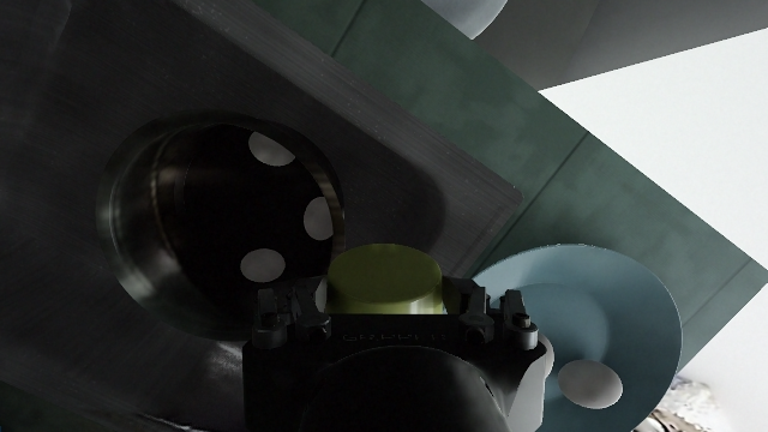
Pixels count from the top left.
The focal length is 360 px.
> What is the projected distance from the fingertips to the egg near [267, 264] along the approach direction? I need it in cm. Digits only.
20.7
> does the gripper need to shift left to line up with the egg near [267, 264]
Yes.
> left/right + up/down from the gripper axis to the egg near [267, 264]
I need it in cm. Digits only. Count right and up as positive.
-13.4, -4.4
